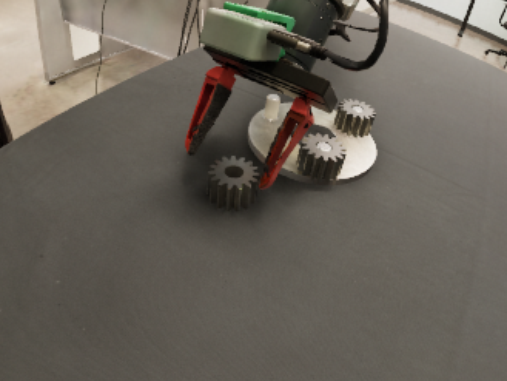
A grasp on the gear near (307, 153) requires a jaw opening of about 4.0 cm.
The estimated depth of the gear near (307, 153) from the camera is 33.9 cm.
